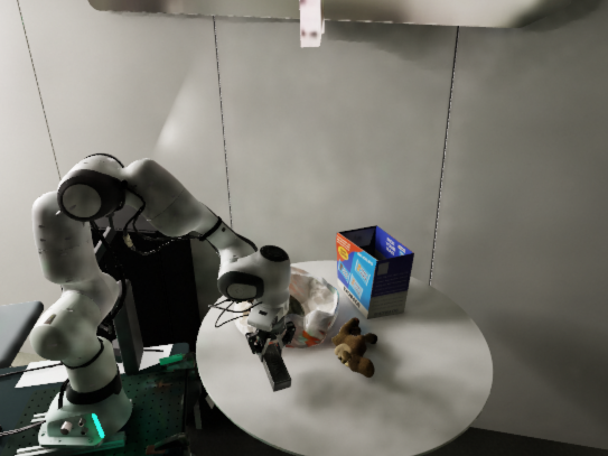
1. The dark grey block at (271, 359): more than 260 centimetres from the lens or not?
No.
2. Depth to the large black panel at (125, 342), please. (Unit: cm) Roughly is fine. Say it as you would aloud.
One hundred twenty centimetres.
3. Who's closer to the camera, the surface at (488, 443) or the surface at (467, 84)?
The surface at (467, 84).
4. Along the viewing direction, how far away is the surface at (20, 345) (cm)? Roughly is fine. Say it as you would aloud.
One hundred sixty centimetres.
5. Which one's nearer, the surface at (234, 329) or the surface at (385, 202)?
The surface at (234, 329).
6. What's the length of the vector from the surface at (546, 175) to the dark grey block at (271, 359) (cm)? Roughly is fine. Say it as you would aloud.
One hundred thirty-five centimetres.
